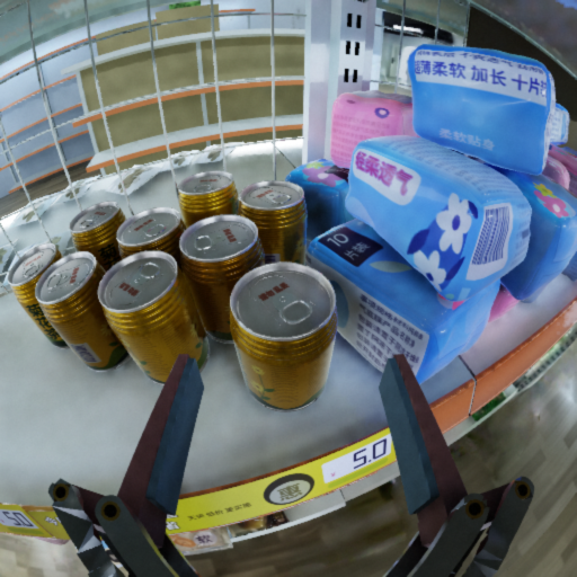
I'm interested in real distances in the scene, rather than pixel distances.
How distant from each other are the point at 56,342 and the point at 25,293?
6.5 cm

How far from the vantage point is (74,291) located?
16.4 centimetres

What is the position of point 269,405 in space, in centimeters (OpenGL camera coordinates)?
(-1.3, -8.1, -19.2)

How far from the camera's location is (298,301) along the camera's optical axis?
0.521 feet

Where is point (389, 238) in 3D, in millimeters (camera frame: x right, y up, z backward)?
(67, 33, -183)

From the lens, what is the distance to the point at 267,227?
0.240 meters

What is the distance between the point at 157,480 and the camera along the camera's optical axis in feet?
0.215

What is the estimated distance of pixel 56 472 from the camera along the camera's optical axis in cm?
14.6

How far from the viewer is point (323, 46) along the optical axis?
0.776 ft

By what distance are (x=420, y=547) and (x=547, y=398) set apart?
1.695m

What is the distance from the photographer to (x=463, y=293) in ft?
0.492

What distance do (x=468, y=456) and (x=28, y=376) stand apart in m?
1.367

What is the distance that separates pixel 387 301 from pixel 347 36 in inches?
10.71

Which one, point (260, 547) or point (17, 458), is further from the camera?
point (260, 547)

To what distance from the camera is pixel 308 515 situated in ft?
2.386

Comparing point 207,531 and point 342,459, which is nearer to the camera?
point 342,459

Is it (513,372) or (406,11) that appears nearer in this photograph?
(513,372)
